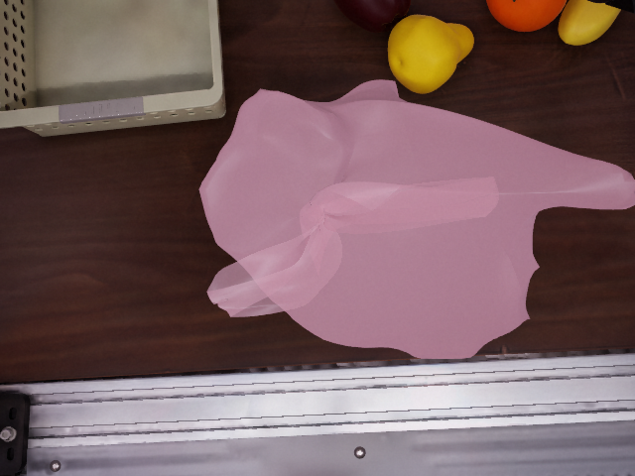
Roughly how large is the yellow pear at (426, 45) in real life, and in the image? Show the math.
True size ≈ 6.4 cm
Opposite edges: (399, 81), (445, 22)
Apparent size = √((445 − 399)² + (81 − 22)²) = 75 px
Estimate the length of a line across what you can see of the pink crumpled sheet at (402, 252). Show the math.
True size ≈ 19.7 cm
Opposite edges: (379, 346), (439, 109)
Apparent size = √((439 − 379)² + (346 − 109)²) = 244 px
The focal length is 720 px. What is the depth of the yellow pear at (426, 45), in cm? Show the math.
Distance from the camera = focal length × true size ÷ apparent size = 720 × 6.4 ÷ 75 = 61.4 cm
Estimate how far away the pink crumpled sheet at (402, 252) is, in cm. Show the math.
Distance from the camera = focal length × true size ÷ apparent size = 720 × 19.7 ÷ 244 = 58.1 cm
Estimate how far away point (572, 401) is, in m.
0.631
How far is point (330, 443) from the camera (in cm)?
63.2
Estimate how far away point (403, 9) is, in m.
0.654
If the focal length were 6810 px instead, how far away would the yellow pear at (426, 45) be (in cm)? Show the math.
Distance from the camera = focal length × true size ÷ apparent size = 6810 × 6.4 ÷ 75 = 581.1 cm
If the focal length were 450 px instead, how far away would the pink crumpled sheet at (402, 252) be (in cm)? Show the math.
Distance from the camera = focal length × true size ÷ apparent size = 450 × 19.7 ÷ 244 = 36.3 cm
